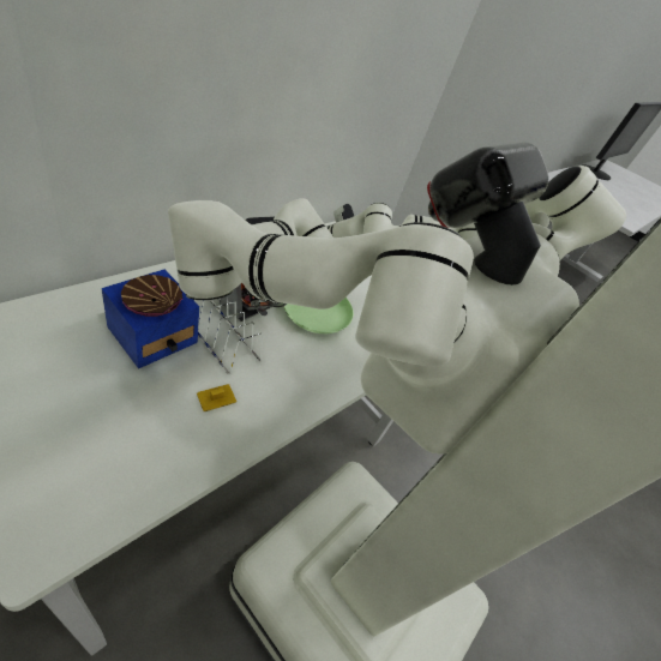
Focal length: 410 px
spatial distance the point at (35, 70) to the lid at pixel (226, 394)	65.5 centimetres
spatial distance the point at (246, 407) to the chest at pixel (133, 331)	26.8 centimetres
spatial distance the striped brown disc at pixel (139, 282) to the point at (230, 14)	56.2 centimetres
spatial distance the point at (521, 546) to the point at (366, 146)	117.5 centimetres
spatial distance the point at (96, 400) to the point at (126, 241)	40.5 centimetres
the striped brown disc at pixel (139, 282) depth from viewpoint	84.1 centimetres
depth at the chest at pixel (133, 331)	77.7 centimetres
